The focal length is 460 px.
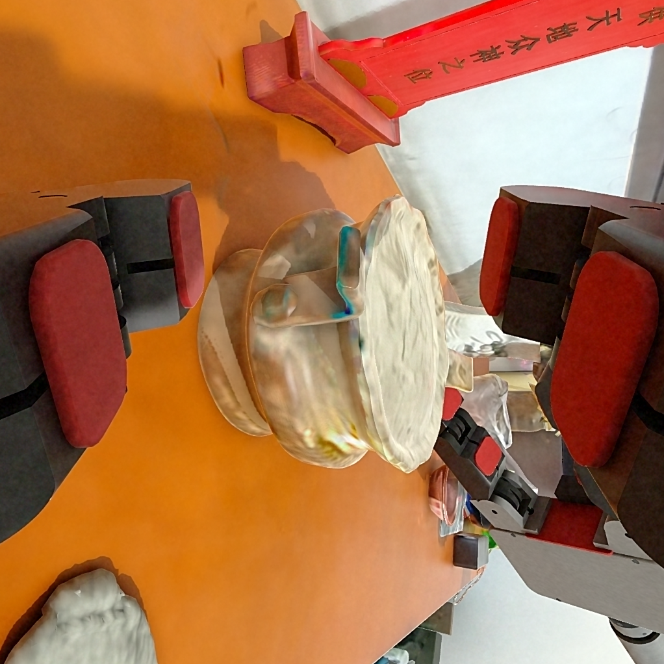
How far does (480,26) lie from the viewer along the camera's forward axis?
11.85 inches

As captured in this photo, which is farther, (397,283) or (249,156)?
(249,156)

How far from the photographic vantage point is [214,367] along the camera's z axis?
0.876 feet

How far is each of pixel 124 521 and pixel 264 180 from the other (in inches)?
9.61

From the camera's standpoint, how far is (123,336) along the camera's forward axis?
0.119 m

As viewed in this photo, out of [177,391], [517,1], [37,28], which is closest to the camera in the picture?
[37,28]

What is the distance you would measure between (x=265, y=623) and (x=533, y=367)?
0.577 metres

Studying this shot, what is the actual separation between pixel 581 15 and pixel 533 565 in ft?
1.554

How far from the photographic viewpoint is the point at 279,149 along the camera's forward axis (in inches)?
14.26

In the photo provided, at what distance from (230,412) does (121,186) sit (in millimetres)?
168

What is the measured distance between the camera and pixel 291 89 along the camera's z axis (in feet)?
1.065

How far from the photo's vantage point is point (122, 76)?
0.232 m

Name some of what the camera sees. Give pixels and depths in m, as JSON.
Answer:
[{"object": "reddish-brown dish", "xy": [438, 490], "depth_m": 0.675}, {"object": "round beige container", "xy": [345, 299], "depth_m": 0.187}, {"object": "small black box", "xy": [469, 546], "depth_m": 0.814}]

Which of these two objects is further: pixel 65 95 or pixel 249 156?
pixel 249 156

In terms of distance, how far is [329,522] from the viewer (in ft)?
1.319

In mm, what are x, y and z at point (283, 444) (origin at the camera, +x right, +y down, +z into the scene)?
(-28, 63, 253)

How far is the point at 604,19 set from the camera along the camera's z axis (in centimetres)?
30.6

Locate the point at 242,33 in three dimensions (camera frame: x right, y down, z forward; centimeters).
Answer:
(-6.3, -20.6, 32.6)
